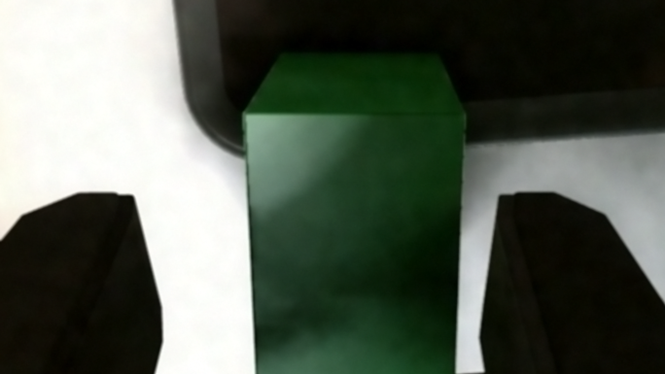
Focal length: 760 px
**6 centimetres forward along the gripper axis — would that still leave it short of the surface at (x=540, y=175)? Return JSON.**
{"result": false}

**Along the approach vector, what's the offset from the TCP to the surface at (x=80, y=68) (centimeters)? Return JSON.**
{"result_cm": 4.2}

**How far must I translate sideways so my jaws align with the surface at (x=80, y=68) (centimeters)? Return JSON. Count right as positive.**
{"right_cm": -4.3}

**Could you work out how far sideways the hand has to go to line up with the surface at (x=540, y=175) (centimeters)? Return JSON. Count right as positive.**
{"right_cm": 3.5}

